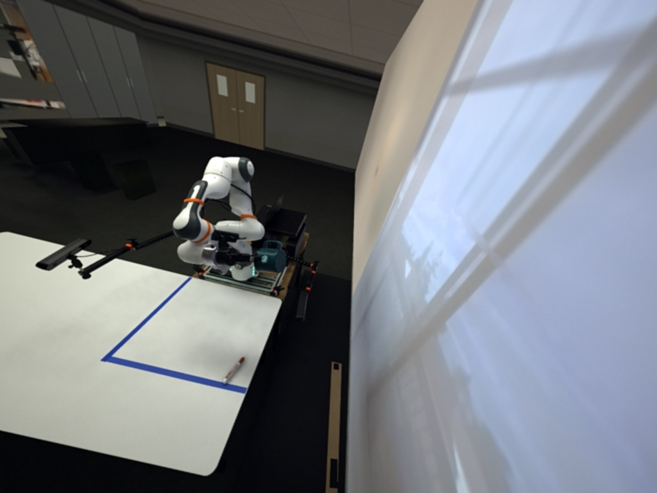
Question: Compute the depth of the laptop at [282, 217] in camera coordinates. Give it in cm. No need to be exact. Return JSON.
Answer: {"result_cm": 157}

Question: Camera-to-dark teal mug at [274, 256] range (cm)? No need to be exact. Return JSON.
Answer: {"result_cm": 75}

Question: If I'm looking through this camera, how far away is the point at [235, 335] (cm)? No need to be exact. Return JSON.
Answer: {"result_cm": 102}

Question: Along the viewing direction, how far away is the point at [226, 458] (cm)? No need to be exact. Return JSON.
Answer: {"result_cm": 116}

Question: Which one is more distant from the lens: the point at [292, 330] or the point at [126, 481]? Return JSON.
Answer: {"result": "point at [292, 330]"}

